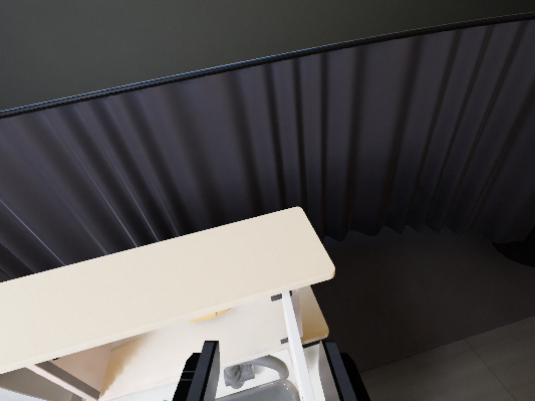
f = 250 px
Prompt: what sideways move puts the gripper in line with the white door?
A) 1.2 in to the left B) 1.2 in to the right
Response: B) 1.2 in to the right

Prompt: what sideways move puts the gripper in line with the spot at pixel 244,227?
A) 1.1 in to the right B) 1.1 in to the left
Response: B) 1.1 in to the left

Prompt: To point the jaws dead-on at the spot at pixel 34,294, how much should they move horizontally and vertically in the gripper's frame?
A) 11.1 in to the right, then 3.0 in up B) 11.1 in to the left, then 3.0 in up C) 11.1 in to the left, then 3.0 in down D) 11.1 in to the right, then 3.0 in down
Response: C) 11.1 in to the left, then 3.0 in down

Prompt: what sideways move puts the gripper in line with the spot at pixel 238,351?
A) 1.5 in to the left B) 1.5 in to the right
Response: A) 1.5 in to the left

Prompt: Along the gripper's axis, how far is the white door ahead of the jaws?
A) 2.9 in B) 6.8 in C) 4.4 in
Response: A) 2.9 in

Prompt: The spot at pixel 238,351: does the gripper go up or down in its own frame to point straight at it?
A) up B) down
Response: B) down

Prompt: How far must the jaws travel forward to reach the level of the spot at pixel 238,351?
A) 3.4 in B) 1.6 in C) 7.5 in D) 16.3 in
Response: C) 7.5 in

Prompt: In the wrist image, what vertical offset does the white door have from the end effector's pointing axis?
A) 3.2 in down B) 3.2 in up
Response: A) 3.2 in down

